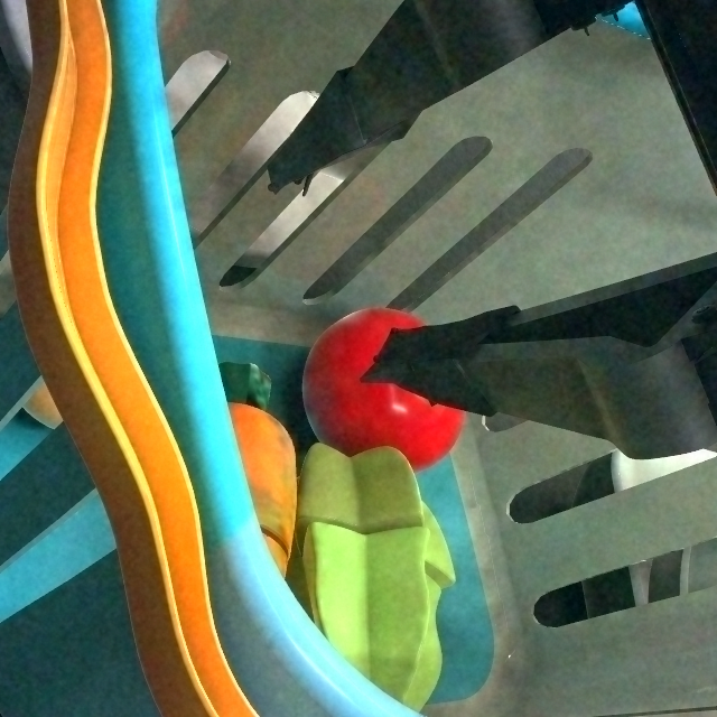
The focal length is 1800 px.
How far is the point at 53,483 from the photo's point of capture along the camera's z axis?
1.141 feet

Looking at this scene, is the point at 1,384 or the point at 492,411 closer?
the point at 492,411

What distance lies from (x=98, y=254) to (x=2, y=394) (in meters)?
0.088

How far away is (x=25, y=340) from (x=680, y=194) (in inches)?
8.07

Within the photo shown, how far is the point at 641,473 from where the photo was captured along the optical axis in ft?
1.731

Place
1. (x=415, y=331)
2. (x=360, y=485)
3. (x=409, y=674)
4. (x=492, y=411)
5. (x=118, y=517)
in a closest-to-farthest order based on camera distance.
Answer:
(x=118, y=517)
(x=492, y=411)
(x=415, y=331)
(x=409, y=674)
(x=360, y=485)

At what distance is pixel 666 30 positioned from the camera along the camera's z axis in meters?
0.288

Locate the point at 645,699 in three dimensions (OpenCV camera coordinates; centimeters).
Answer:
(7.4, 8.8, 46.4)

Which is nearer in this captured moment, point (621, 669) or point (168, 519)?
point (168, 519)

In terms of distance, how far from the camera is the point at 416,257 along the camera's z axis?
0.493 meters

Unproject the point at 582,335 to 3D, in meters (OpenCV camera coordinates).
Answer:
(0.043, -0.004, 0.350)

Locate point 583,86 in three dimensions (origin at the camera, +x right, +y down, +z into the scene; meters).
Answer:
(0.056, -0.068, 0.451)

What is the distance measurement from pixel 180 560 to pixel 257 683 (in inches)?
0.93

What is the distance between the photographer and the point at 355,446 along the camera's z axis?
46.6cm

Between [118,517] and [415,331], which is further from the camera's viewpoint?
[415,331]

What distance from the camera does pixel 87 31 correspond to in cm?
31.4

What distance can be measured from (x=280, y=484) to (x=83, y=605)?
0.091 meters

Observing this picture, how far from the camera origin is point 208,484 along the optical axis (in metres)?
0.285

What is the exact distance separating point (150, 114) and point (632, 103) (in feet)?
0.626

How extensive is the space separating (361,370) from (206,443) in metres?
0.178

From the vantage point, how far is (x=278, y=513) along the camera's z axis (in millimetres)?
418

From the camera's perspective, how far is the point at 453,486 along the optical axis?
51.9 cm

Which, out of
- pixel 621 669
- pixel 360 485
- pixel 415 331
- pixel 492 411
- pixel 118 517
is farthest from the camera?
pixel 621 669
